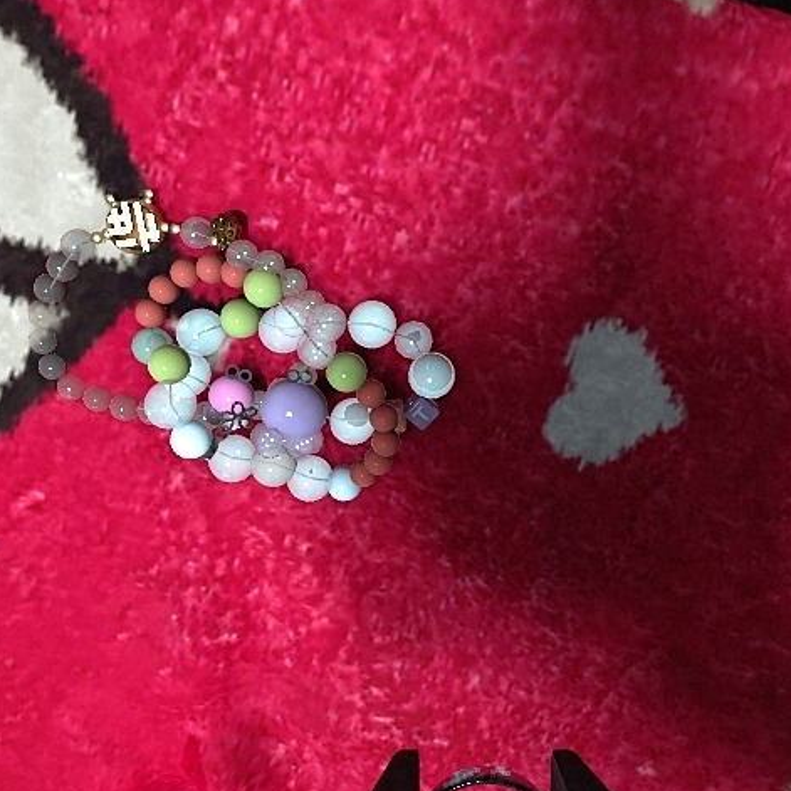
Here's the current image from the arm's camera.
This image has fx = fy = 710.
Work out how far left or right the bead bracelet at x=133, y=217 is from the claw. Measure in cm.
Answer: 7 centimeters left
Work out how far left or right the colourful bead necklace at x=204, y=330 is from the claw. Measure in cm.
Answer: 5 centimeters left
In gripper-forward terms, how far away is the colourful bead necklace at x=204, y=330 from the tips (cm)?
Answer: approx. 5 centimeters
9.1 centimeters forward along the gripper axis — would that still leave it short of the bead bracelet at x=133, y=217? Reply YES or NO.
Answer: NO
